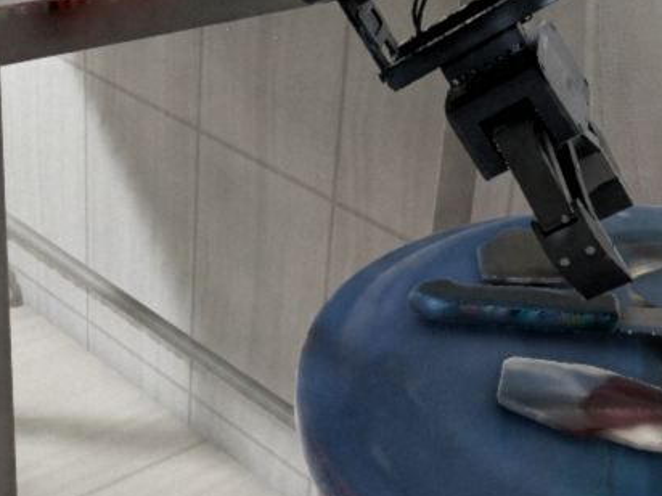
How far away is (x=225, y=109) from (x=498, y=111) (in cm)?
102.9

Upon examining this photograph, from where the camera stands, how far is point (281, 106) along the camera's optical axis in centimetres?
157.5

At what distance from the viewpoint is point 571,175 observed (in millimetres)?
656

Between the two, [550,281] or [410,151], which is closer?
[550,281]

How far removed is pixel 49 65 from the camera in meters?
1.934

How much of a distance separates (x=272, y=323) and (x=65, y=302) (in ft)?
1.674

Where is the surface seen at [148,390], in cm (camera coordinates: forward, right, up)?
(197.5, -26.7, -21.0)

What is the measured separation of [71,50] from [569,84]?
1.119ft

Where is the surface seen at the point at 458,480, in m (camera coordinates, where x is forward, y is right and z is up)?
(0.706, 0.068, -0.123)

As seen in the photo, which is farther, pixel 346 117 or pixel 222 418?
pixel 222 418

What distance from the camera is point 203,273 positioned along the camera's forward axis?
5.869 ft

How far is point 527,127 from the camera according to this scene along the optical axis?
634 millimetres

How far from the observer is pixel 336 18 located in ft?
4.808

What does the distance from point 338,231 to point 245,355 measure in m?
0.289

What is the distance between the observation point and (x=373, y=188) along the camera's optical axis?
149.5 cm

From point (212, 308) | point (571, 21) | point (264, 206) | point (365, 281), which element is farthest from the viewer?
point (212, 308)

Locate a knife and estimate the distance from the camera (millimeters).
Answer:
[661,321], 815 millimeters

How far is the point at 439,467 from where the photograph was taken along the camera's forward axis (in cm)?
71.7
